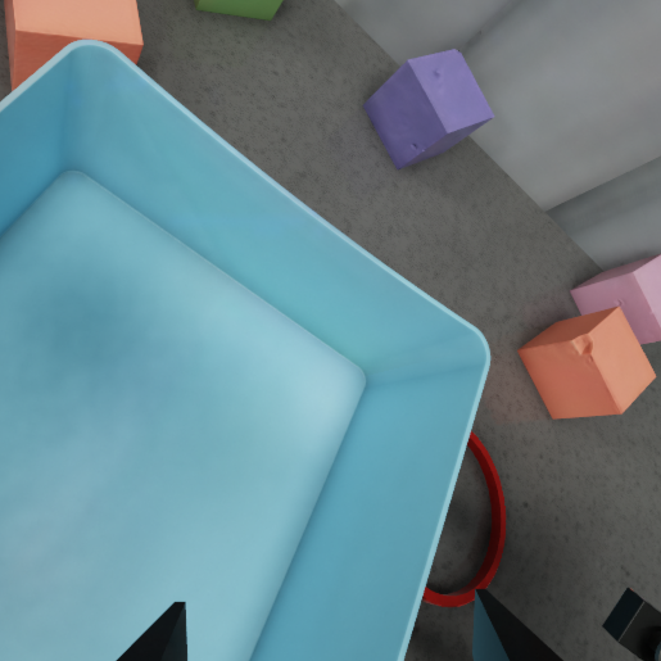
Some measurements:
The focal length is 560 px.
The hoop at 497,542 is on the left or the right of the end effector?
Right
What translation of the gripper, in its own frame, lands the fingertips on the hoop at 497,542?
Right by 11.6 centimetres, then down by 18.1 centimetres, then forward by 27.1 centimetres
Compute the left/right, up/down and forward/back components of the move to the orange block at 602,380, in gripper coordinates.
Right by 19.9 centimetres, then down by 8.4 centimetres, then forward by 31.3 centimetres
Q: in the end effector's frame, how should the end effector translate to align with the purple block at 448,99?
Right by 9.2 centimetres, then up by 11.6 centimetres
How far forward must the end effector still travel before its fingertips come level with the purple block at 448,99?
Around 35.4 centimetres
